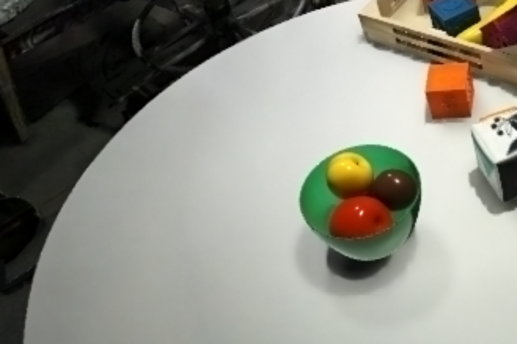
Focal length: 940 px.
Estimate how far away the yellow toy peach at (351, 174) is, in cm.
116.0
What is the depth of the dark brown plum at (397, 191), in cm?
111.9
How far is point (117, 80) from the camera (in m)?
2.975
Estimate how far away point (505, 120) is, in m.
1.164
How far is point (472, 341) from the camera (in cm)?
105.6
